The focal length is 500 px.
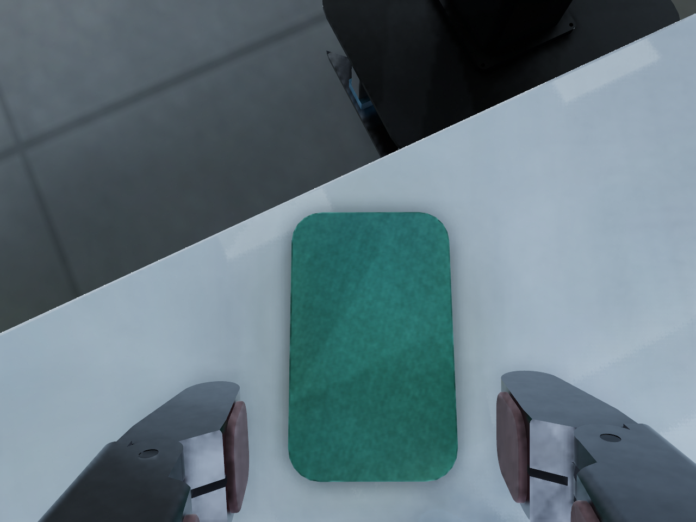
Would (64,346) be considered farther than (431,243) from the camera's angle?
Yes

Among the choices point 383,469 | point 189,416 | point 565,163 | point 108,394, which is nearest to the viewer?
point 189,416

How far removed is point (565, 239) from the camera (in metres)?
0.245

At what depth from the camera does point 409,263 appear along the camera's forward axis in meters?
0.212

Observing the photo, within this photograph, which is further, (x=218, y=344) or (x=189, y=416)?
(x=218, y=344)

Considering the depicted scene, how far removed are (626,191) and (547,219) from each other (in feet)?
0.141

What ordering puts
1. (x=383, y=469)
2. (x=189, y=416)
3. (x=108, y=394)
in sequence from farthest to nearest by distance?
1. (x=108, y=394)
2. (x=383, y=469)
3. (x=189, y=416)

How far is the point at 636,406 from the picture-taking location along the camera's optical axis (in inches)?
9.06

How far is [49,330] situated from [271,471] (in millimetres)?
124

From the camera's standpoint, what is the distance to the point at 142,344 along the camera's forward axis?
0.236 m

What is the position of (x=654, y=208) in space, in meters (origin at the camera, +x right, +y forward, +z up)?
(0.152, 0.248, 0.026)

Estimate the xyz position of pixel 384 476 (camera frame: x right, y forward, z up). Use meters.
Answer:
(0.014, 0.197, -0.084)

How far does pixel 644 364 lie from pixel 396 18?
734mm

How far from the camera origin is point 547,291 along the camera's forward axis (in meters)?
0.240

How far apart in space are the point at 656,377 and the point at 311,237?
0.565 ft

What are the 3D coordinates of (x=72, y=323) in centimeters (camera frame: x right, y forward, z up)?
(-13.1, 23.7, -3.0)

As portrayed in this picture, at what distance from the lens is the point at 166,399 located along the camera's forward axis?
0.758 feet

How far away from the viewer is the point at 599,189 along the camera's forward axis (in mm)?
249

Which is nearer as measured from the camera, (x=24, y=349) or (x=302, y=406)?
(x=302, y=406)

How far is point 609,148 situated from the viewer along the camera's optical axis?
0.253 meters

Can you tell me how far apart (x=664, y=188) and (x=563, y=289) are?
0.243 feet

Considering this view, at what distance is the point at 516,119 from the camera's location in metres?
0.256

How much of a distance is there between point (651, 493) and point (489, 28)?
0.762m
